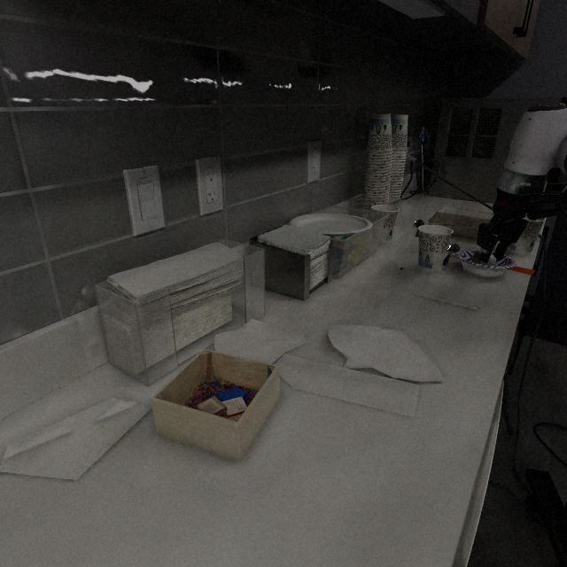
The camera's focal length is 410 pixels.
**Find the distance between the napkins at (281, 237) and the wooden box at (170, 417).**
20.8 inches

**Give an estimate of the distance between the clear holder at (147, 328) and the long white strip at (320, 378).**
11.4 inches

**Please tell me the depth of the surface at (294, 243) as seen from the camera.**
36.9 inches

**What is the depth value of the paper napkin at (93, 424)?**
22.8 inches

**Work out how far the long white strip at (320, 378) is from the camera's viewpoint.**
26.8 inches

